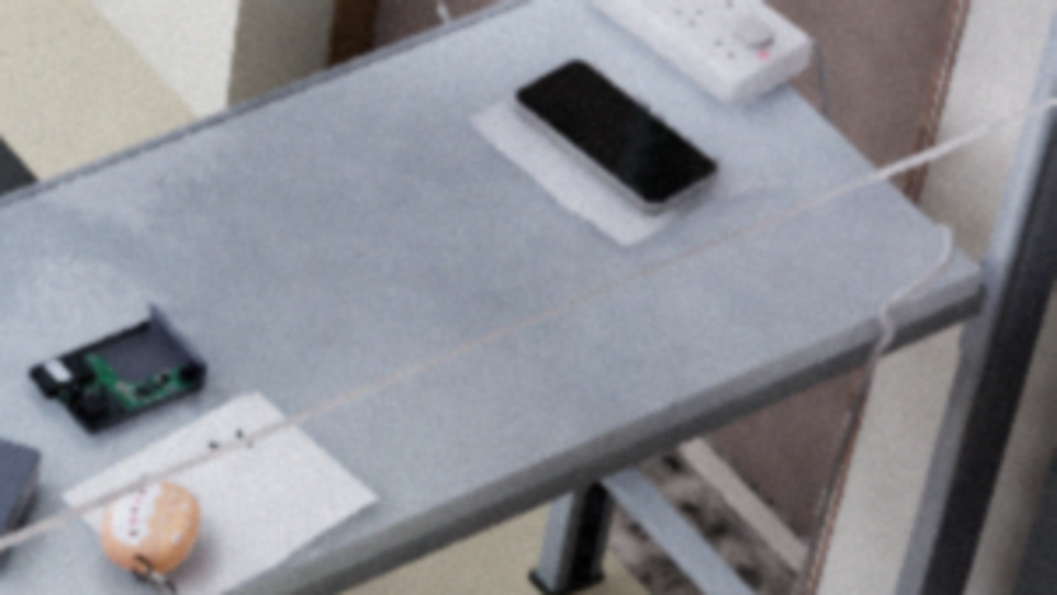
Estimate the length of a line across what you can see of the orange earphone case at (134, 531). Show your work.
Physical size ≈ 6.1 cm
Endpoints: (101, 521), (189, 549)
Size in pixels = √((189 − 101)² + (549 − 521)²) = 92 px
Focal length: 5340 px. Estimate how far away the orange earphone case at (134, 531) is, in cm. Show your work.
Distance = focal length × physical size / size in pixels = 5340 × 6.1 / 92 = 354.1 cm
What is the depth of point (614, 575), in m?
4.564
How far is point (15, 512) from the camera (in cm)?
354.5
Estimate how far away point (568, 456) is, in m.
3.660
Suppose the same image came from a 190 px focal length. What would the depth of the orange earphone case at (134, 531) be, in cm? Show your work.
Distance = focal length × physical size / size in pixels = 190 × 6.1 / 92 = 12.6 cm
